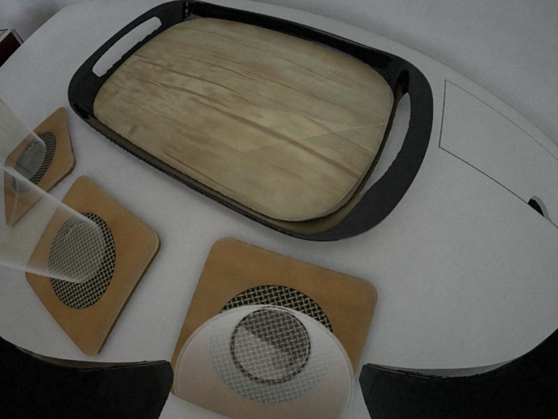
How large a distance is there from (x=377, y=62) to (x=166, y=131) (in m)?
0.28

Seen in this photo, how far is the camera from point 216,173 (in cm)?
24.3

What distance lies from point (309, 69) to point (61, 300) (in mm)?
390

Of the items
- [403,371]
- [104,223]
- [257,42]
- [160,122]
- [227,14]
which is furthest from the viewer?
[227,14]

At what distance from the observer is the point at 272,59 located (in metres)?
0.30

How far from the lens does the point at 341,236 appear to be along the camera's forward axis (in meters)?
0.19

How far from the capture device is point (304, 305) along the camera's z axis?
0.20 metres

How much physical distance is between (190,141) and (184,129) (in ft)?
0.07

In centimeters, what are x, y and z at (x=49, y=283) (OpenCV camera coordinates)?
(-24.8, 8.0, 19.9)

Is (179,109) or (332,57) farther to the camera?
(332,57)

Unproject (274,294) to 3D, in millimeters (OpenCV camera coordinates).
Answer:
(-4, 69, 204)

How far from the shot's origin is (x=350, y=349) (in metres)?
0.19

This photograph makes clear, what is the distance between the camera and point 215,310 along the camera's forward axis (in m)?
0.20

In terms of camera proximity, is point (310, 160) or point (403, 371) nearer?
point (403, 371)

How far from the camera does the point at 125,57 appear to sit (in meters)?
0.32

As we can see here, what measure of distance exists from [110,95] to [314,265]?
341mm

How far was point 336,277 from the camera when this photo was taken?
209 mm
